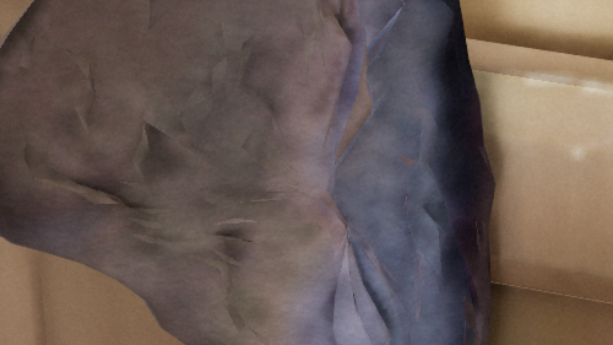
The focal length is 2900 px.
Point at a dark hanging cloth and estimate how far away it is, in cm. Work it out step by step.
Location: (180, 54)
Endpoints: (31, 1), (459, 1)
Size in pixels = 459 - 31 = 428 px
Physical size ~ 8.6 cm
Distance from the camera = focal length * physical size / size in pixels = 2900 * 8.6 / 428 = 58.3 cm
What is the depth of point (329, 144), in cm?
58.1
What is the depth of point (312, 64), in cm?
56.8
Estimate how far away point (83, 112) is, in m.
0.558
